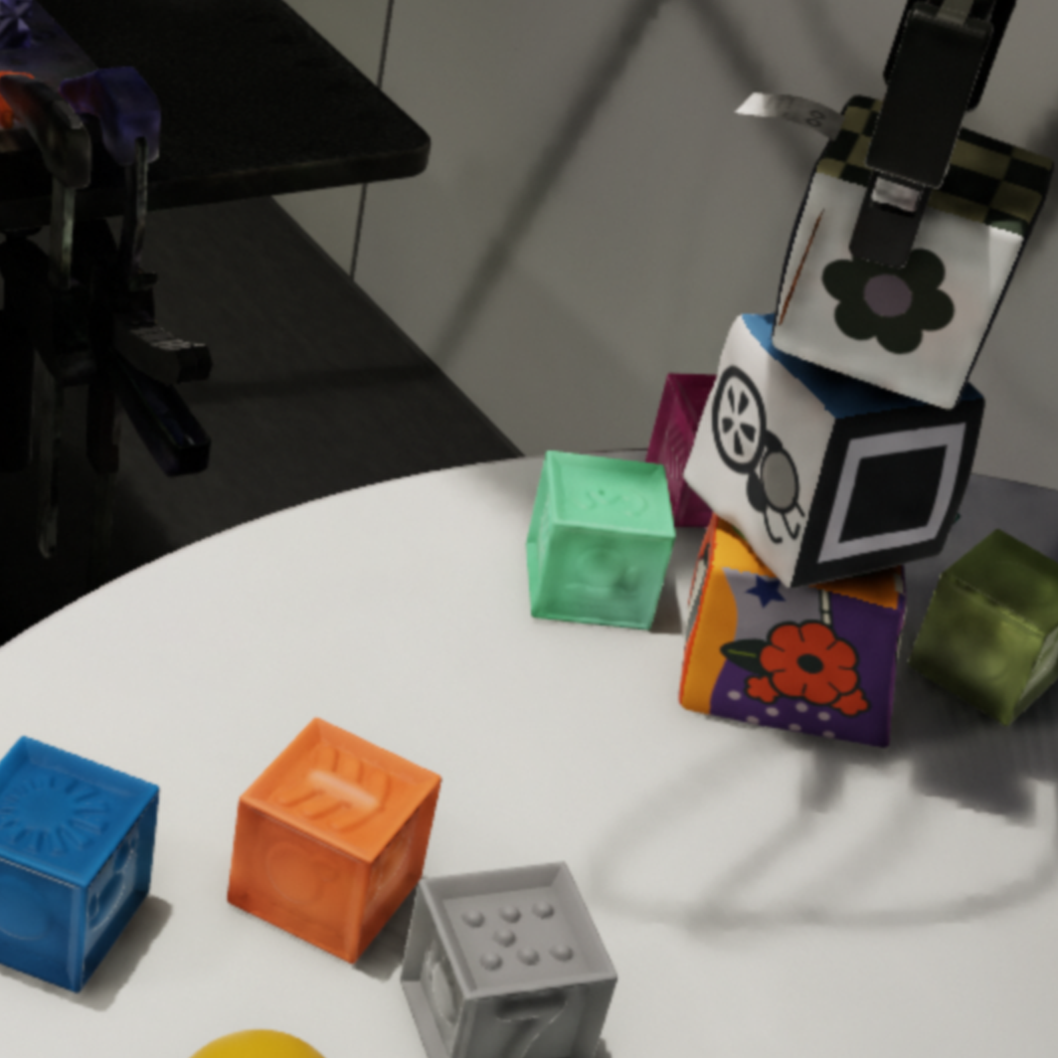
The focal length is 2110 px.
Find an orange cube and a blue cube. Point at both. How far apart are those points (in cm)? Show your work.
Orange cube: pixel (322, 799), depth ≈ 74.2 cm
Blue cube: pixel (51, 882), depth ≈ 69.8 cm
Gap in the image plane ≈ 8.9 cm
Depth gap = 74.2 − 69.8 = 4.4 cm
Distance = √(gap in the image plane² + depth gap²) = √(8.9² + 4.4²) = 9.9 cm
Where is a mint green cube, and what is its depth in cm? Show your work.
Position in the image: (596, 552)
Edges: (590, 623), (610, 458)
Size in the image = √((610 − 590)² + (623 − 458)²) = 166 px
True size ≈ 7.4 cm
Depth = focal length × true size / size in the image = 2110 × 7.4 / 166 = 94.1 cm
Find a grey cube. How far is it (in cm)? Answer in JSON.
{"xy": [475, 982], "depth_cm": 69.3}
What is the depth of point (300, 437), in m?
2.31
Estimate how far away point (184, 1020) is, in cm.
72.2
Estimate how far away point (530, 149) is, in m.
2.20
